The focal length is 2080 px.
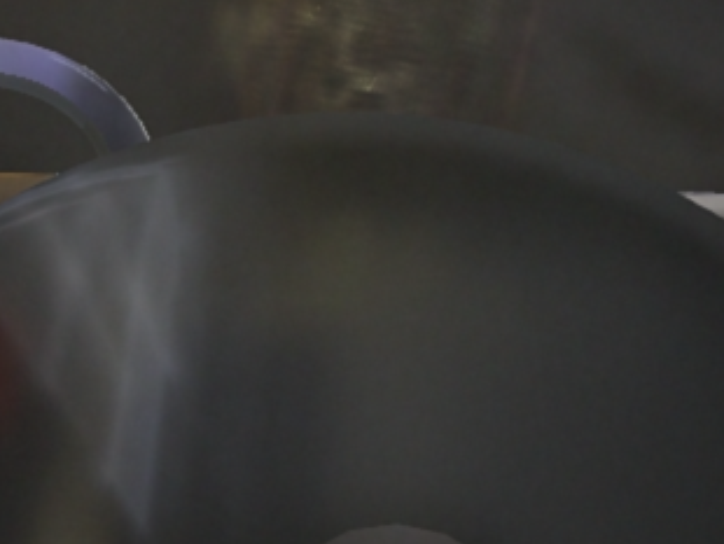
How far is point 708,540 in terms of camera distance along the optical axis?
0.41 meters

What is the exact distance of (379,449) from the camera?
0.41 meters

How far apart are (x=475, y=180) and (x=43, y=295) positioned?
96 millimetres

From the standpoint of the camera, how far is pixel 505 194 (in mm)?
446

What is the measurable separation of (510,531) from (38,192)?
0.408 ft

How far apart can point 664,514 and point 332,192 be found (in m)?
0.10

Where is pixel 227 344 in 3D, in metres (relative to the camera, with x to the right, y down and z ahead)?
(-0.027, 0.014, 0.414)

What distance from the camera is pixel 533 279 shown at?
0.43 m

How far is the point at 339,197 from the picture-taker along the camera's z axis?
1.445 feet

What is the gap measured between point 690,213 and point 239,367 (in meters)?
0.11

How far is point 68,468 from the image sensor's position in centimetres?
40.2

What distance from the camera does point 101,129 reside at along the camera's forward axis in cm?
45.3

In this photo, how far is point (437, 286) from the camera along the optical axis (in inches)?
16.77

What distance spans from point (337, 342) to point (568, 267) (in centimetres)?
5.4

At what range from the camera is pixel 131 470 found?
0.40 metres

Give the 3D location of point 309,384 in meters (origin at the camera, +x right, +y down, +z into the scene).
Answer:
(-0.010, 0.022, 0.411)

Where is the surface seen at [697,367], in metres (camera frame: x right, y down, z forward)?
(0.068, 0.019, 0.427)

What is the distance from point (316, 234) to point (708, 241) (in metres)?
0.09
